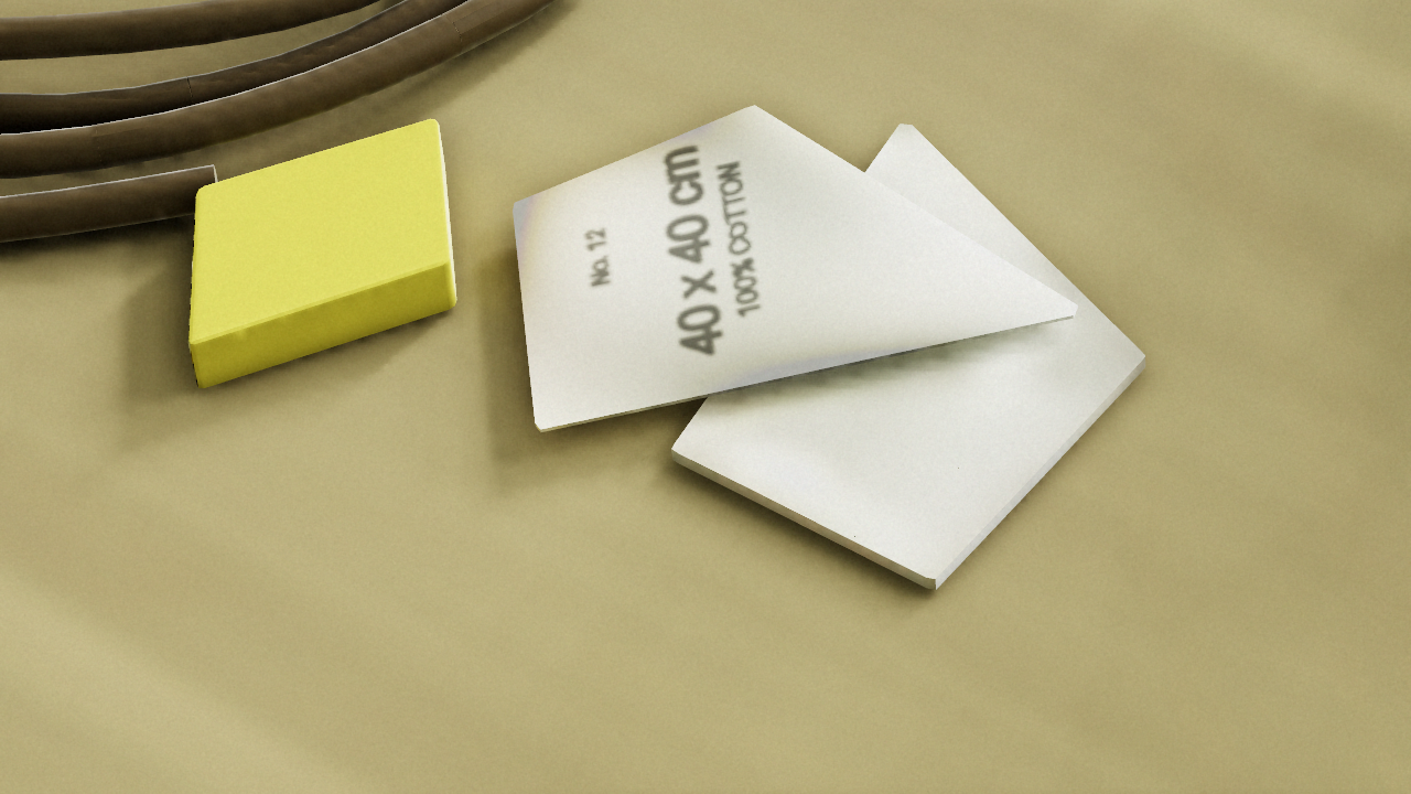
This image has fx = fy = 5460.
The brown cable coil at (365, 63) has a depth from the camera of 28.4 inches.
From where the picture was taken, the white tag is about 27.0 inches away.
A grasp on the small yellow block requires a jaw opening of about 1.4 inches.
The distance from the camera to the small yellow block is 27.6 inches.
